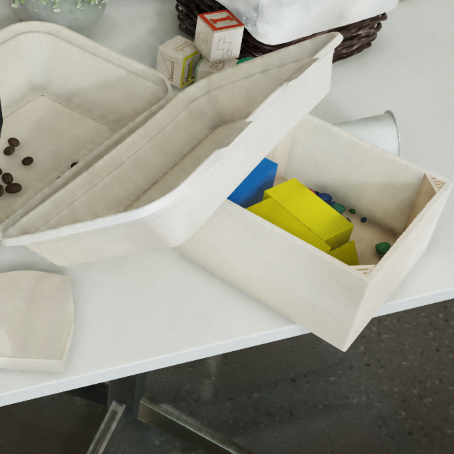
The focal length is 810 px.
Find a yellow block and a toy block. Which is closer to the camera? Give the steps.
Yellow block: at (304, 209), depth ≈ 54.4 cm
Toy block: at (212, 42), depth ≈ 67.1 cm
Compare the depths: 54.4 < 67.1
Answer: yellow block
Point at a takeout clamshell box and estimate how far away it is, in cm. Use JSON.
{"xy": [195, 160], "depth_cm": 52.8}
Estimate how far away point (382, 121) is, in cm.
61.0
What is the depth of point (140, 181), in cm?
54.5
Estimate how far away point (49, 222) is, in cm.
49.7
